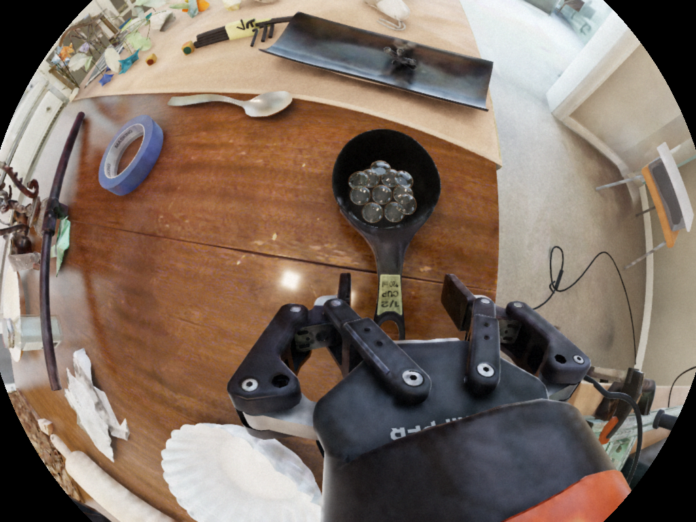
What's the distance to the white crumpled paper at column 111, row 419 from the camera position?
17.7 centimetres.
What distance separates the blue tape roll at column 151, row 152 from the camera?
21.3 centimetres.
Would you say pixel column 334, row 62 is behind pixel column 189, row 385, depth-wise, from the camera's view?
Yes.
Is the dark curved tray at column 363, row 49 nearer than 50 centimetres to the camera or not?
Yes.
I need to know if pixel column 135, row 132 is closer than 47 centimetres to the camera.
Yes.
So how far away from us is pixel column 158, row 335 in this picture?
19.6 centimetres.
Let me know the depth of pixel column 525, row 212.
100.7 centimetres.
